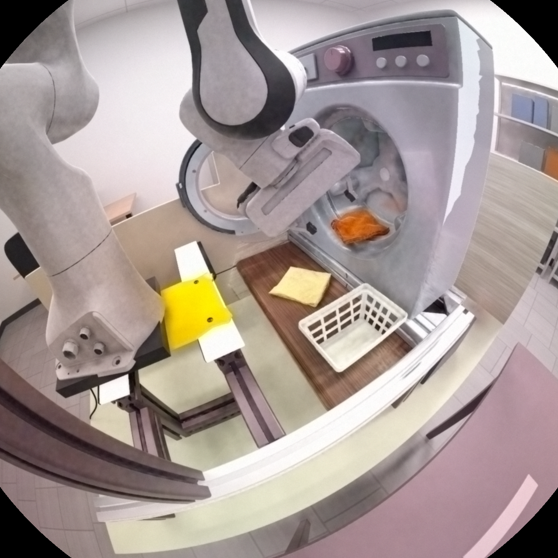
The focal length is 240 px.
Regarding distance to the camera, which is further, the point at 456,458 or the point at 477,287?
the point at 477,287

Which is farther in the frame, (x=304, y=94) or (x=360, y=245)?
(x=360, y=245)

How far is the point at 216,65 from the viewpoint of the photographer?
0.14 m

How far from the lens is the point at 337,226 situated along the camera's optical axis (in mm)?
446

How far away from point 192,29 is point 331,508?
4.476 feet

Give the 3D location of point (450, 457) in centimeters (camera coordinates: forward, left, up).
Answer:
(28.0, -32.2, -33.6)

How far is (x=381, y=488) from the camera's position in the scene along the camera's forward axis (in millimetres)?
706

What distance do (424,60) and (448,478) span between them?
2.059ft

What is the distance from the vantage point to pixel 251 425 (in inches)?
10.53

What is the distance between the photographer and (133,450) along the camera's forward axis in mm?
128

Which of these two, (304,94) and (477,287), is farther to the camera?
(477,287)

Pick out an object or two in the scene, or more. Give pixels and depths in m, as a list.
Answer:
- orange cloth (362, 224): 0.443 m
- yellow cloth (306, 290): 0.490 m
- white plastic basket (352, 338): 0.390 m
- washing machine dial (338, 57): 0.230 m

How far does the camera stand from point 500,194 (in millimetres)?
368

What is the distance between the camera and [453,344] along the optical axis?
1.132ft

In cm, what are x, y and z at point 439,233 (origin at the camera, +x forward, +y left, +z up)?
(24.9, -19.8, 5.7)

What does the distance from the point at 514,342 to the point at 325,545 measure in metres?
1.75

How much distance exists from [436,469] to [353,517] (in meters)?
0.76

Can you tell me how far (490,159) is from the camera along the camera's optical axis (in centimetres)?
35.4
